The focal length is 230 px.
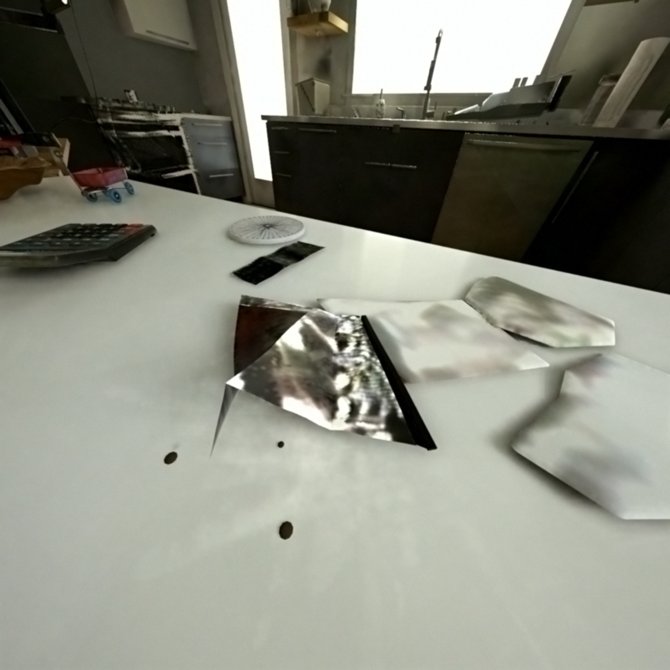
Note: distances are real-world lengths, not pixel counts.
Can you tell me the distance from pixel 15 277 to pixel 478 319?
41.1cm

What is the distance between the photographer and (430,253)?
28.4 centimetres

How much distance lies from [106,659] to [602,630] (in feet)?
0.480

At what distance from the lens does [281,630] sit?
0.068 metres

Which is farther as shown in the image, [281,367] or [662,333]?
[662,333]

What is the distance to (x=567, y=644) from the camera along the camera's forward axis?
68 millimetres

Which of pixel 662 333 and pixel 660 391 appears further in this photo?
pixel 662 333

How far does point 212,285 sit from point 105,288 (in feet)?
0.298

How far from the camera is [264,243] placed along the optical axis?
0.282m

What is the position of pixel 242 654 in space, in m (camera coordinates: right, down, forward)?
(-0.026, 0.091, 0.065)

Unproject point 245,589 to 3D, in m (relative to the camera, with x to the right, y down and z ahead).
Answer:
(-0.029, 0.083, 0.074)

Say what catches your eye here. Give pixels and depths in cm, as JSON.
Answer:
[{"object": "red toy wagon", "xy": [101, 181], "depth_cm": 37.9}, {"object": "white wrapper", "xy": [543, 315], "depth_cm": 17.7}, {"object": "white round coaster", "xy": [248, 227], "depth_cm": 31.0}, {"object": "flat white-grey sheet", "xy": [428, 355], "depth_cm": 14.9}, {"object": "black strip", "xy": [264, 267], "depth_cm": 23.6}, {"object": "grey calculator", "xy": [48, 253], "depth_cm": 19.0}]

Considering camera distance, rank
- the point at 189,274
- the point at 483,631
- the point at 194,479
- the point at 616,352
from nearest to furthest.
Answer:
the point at 483,631
the point at 194,479
the point at 616,352
the point at 189,274

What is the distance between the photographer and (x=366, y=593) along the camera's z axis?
0.074m

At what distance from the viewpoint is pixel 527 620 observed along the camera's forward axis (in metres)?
0.071

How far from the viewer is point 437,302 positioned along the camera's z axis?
0.633 feet

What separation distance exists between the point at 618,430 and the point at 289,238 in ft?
1.043

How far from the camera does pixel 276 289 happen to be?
0.209 meters
